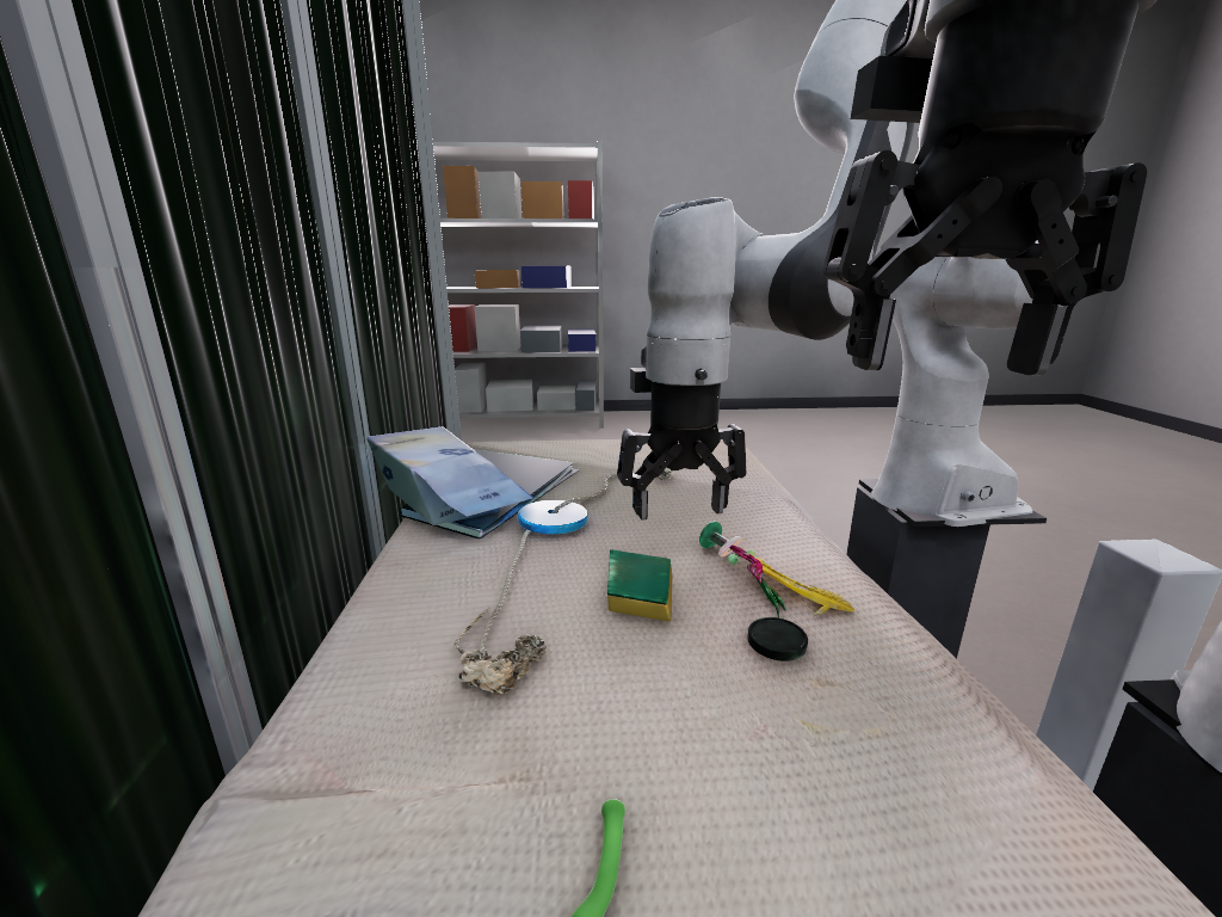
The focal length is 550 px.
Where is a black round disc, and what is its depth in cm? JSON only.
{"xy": [775, 635], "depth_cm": 55.0}
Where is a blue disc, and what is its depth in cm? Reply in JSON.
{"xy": [575, 514], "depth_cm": 80.8}
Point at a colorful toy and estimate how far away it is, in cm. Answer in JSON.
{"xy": [707, 540], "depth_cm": 73.2}
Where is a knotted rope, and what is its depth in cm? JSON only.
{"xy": [520, 660], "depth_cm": 50.3}
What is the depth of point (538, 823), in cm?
37.4
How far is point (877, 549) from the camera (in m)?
0.889
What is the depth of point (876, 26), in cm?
53.8
